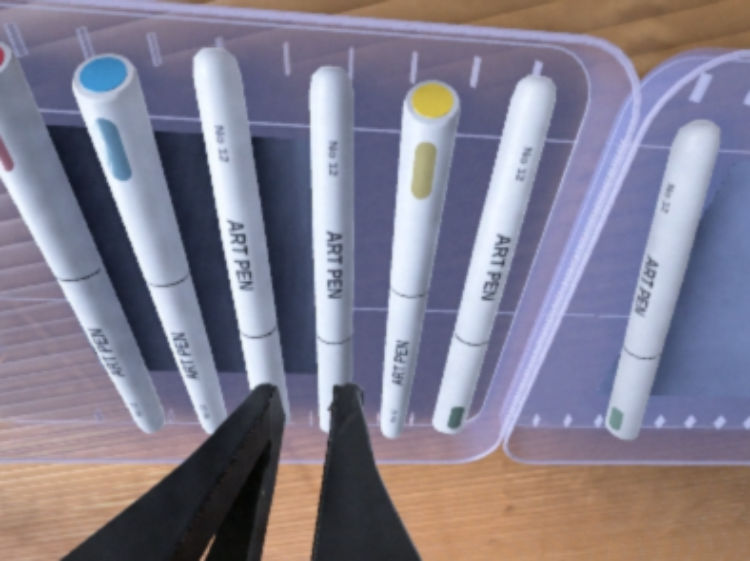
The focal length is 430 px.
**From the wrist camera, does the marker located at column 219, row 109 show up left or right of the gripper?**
left

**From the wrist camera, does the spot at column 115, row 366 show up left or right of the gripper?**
left

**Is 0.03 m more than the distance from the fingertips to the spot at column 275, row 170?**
no

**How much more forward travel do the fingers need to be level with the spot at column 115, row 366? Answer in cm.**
~2.6 cm

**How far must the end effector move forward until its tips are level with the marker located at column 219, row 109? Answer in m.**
~0.023 m

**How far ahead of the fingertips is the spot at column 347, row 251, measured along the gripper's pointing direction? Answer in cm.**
~2.7 cm

